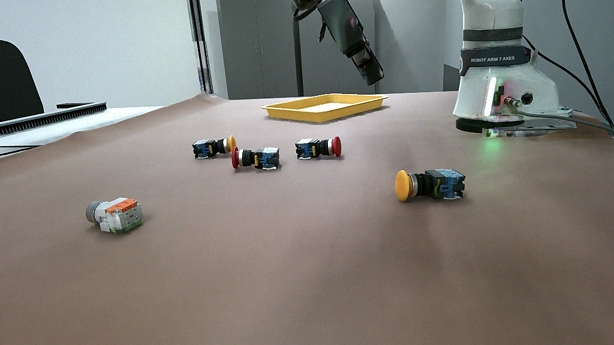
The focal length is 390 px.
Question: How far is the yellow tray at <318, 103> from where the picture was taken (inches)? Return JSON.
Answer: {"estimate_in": 53.4}

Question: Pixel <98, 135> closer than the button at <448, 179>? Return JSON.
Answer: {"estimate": false}

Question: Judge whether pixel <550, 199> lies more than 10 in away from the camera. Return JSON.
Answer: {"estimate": true}

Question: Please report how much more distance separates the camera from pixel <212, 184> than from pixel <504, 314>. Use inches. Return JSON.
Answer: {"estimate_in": 12.9}

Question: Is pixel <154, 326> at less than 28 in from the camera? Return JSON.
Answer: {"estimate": true}

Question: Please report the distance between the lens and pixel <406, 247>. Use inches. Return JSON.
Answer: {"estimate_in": 15.2}

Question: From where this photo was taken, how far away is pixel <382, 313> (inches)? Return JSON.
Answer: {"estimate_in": 11.5}

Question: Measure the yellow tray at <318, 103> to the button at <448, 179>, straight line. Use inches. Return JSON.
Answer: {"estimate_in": 36.1}

